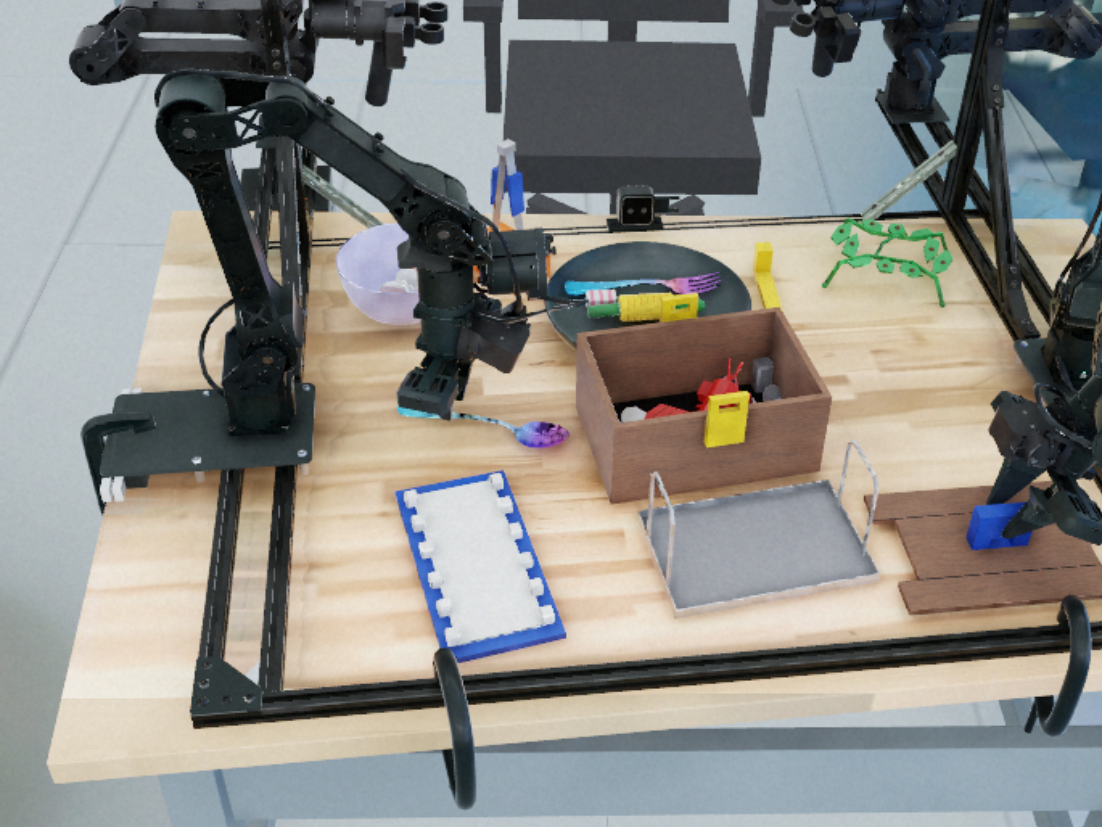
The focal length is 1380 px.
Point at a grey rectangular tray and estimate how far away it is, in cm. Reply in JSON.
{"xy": [774, 565], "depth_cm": 136.9}
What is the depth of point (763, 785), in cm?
153.1
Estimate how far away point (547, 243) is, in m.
1.397
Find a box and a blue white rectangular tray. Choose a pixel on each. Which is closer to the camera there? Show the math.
Box: at (776, 377), depth ≈ 155.3 cm
Blue white rectangular tray: at (475, 539), depth ≈ 137.2 cm
Depths: 137.2 < 155.3
Answer: blue white rectangular tray
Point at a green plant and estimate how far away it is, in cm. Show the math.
Position in the image: (917, 235)
Edges: (841, 252), (947, 269)
Apparent size = √((947 - 841)² + (269 - 252)²) = 107 px
True size ≈ 13.3 cm
Depth = focal length × true size / apparent size = 1380 × 13.3 / 107 = 171.5 cm
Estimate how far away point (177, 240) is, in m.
1.783
